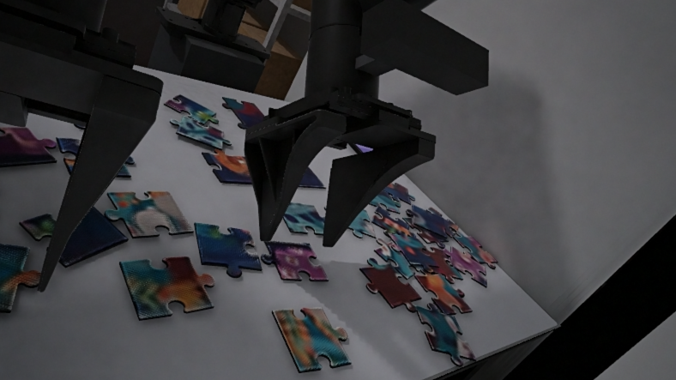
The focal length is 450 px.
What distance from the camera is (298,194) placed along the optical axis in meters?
0.457

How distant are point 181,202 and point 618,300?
62.9 centimetres

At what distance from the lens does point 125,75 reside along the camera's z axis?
0.520 feet

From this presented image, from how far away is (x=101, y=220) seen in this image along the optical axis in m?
0.290

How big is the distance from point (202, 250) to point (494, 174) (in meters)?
0.399

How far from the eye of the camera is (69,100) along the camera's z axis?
0.597ft

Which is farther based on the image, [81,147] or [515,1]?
[515,1]

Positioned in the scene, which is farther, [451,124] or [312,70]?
[451,124]

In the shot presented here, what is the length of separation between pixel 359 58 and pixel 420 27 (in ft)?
0.223

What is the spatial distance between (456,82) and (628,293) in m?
0.553

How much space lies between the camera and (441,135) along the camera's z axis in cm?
63.2

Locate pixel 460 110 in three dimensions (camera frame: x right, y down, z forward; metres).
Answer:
(0.166, -0.109, 0.613)

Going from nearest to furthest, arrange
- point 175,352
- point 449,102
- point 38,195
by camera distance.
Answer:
point 175,352 → point 38,195 → point 449,102

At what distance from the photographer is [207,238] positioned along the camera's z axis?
1.071 ft

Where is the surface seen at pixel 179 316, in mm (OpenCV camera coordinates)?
(-94, 75, 262)

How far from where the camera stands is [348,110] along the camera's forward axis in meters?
0.292

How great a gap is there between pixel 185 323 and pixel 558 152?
0.448 m

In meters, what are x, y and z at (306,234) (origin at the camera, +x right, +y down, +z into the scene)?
(-0.028, 0.040, 0.402)

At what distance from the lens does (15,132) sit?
318 millimetres

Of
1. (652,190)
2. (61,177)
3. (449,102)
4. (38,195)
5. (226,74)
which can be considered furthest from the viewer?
(226,74)

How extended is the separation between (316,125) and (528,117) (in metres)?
0.373

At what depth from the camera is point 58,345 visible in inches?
8.37

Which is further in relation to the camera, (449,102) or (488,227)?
(449,102)
